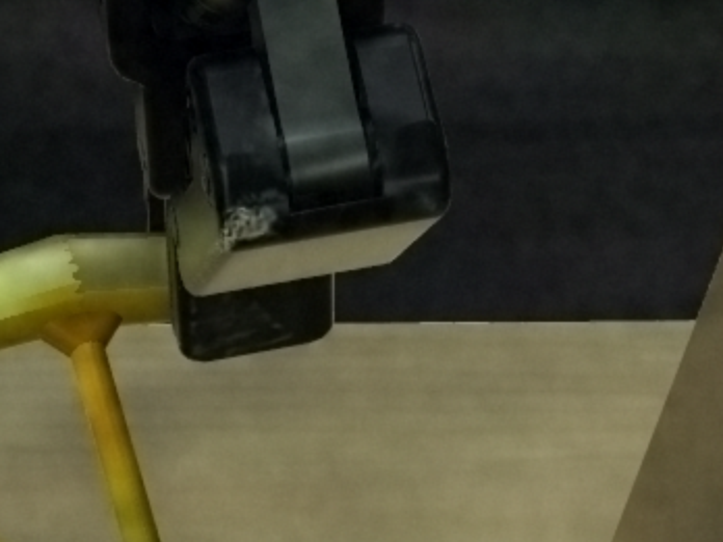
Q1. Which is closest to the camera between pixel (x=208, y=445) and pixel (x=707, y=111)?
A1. pixel (x=208, y=445)

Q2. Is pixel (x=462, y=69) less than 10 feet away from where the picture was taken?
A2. Yes.

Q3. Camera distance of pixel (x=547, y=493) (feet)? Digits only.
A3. 2.2

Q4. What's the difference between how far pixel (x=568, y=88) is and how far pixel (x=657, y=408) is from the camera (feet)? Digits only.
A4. 3.6

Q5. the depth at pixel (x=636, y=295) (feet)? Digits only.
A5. 5.6

